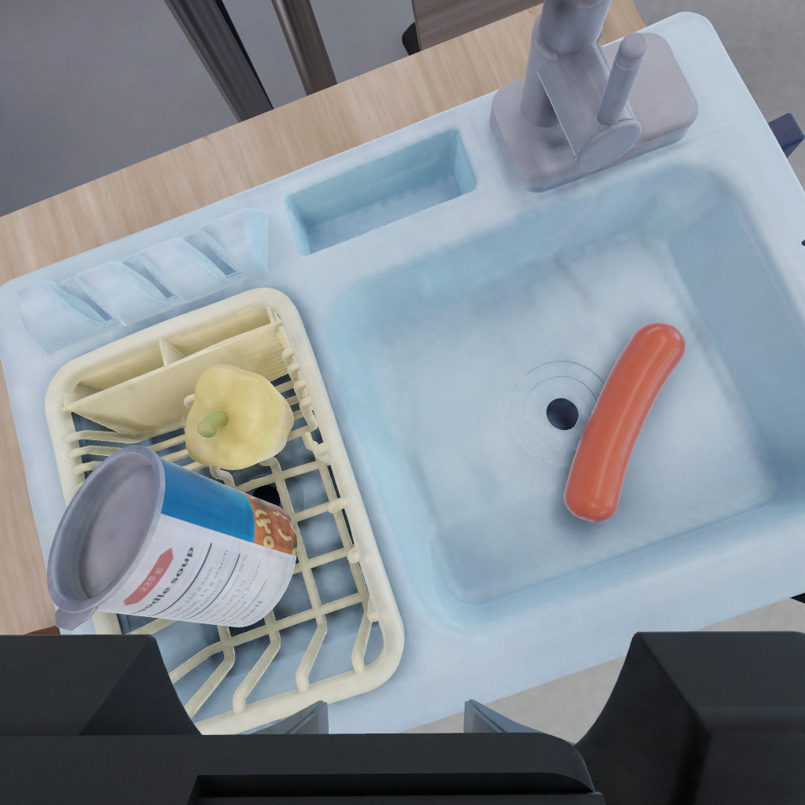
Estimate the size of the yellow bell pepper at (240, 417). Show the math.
Real size ≈ 4.3 cm
Edge pixels: (226, 469), (253, 372)
Apparent size = √((253 − 226)² + (469 − 372)²) = 101 px
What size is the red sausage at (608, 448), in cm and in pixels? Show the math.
Real size ≈ 11.0 cm
Edge pixels: (579, 518), (664, 322)
Apparent size = √((664 − 579)² + (518 − 322)²) = 214 px
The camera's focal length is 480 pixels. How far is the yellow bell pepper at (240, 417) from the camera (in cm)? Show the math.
Depth = focal length × real size ÷ apparent size = 480 × 4.3 ÷ 101 = 20.4 cm
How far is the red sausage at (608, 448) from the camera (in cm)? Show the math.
Depth = focal length × real size ÷ apparent size = 480 × 11.0 ÷ 214 = 24.7 cm
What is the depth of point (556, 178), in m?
0.220
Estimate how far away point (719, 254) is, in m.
0.242
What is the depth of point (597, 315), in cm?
27.8
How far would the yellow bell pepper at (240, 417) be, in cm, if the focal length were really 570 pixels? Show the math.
Depth = focal length × real size ÷ apparent size = 570 × 4.3 ÷ 101 = 24.3 cm
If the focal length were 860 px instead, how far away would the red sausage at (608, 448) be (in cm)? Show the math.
Depth = focal length × real size ÷ apparent size = 860 × 11.0 ÷ 214 = 44.2 cm
